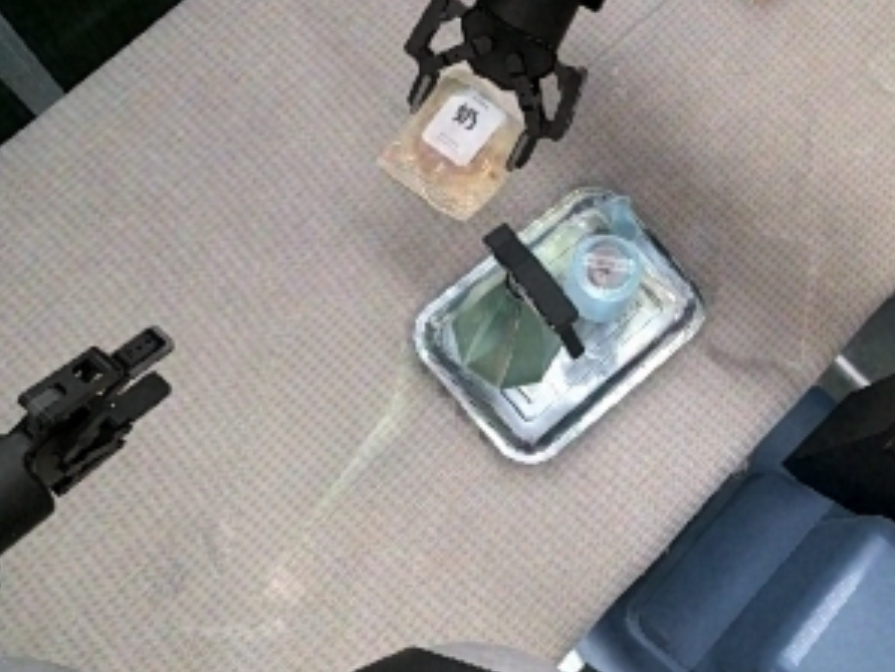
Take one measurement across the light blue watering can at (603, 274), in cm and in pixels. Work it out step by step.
Real size ≈ 12.1 cm
Endpoints: (589, 319), (629, 199)
Size in pixels = √((629 − 589)² + (319 − 199)²) = 126 px
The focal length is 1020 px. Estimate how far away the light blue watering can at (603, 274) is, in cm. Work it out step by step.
Distance from the camera = focal length × real size ÷ size in pixels = 1020 × 12.1 ÷ 126 = 98.0 cm
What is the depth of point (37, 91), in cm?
144.5
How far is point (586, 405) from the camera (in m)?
0.985
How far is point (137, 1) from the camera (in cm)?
150.9
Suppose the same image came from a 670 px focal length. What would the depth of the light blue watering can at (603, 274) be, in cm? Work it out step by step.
Distance from the camera = focal length × real size ÷ size in pixels = 670 × 12.1 ÷ 126 = 64.3 cm
